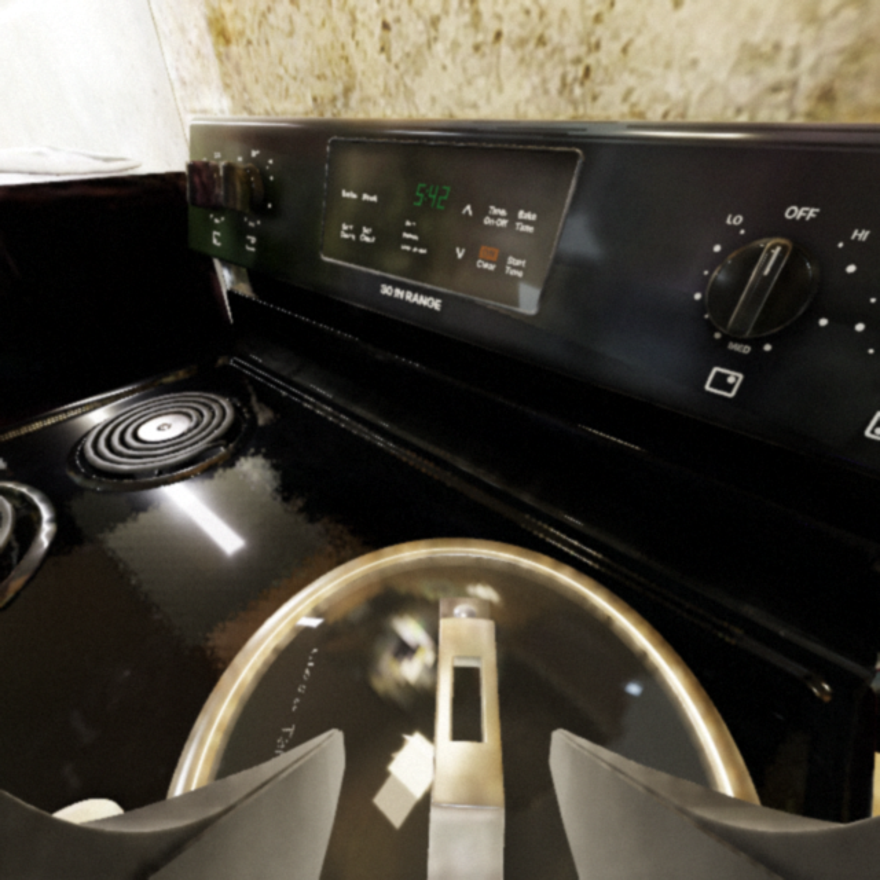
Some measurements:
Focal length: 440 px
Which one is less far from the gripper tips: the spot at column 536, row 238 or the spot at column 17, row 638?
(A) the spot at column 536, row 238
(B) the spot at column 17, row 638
(A) the spot at column 536, row 238
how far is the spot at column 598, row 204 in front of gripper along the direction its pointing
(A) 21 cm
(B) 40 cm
(A) 21 cm
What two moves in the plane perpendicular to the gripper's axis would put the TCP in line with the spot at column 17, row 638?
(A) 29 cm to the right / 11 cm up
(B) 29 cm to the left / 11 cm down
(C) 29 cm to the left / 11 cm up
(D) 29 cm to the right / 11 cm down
(B) 29 cm to the left / 11 cm down
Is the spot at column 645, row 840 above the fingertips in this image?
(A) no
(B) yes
(A) no
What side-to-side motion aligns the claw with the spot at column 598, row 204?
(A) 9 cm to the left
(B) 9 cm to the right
(B) 9 cm to the right
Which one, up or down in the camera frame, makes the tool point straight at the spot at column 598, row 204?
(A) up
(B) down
(A) up
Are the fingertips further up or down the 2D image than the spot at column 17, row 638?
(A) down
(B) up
(A) down
